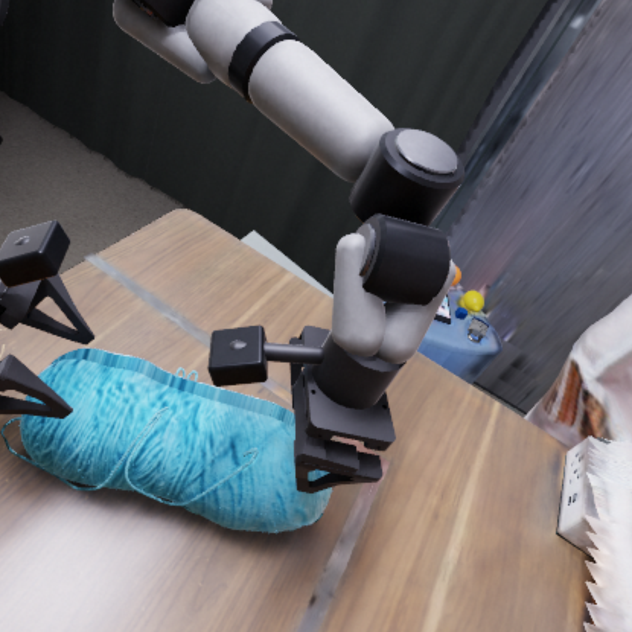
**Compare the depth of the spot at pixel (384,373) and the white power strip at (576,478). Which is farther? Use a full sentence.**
In terms of distance to the camera, between the spot at pixel (384,373) and the white power strip at (576,478) the larger belongs to the white power strip at (576,478).

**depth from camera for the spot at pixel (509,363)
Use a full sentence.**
The spot at pixel (509,363) lies at roughly 215.0cm from the camera.

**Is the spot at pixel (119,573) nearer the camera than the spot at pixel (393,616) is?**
yes

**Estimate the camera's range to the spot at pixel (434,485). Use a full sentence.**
The camera sees the spot at pixel (434,485) at a depth of 65.0cm.

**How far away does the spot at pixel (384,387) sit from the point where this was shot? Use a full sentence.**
The estimated depth of the spot at pixel (384,387) from the camera is 39.8cm.

